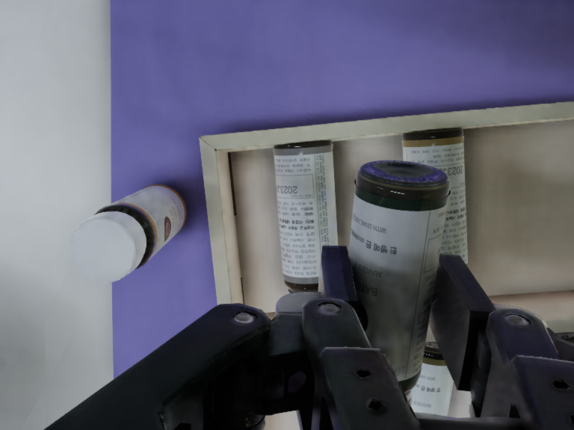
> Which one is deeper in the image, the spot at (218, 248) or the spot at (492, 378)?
the spot at (218, 248)
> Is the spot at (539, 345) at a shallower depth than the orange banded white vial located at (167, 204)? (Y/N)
Y
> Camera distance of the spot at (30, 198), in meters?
0.261 meters
